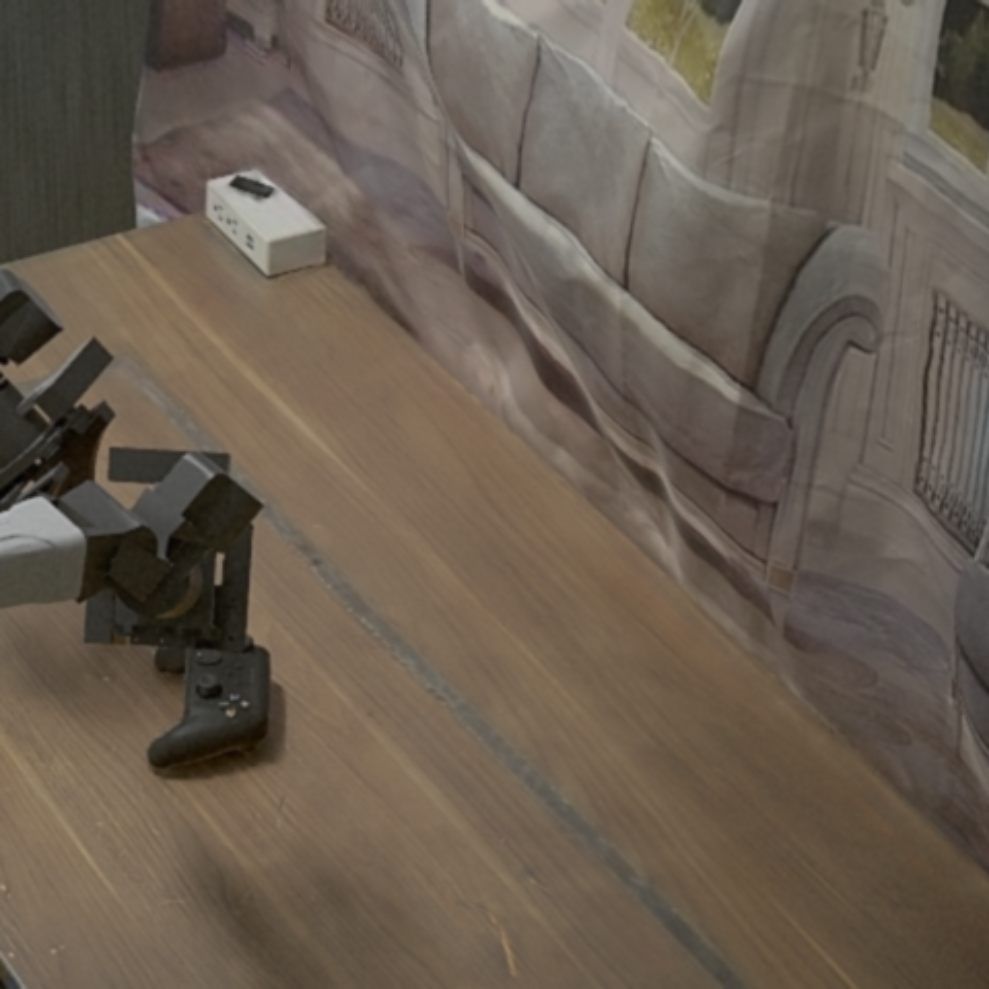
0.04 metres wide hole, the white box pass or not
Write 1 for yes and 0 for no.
0
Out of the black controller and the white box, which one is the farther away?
the white box
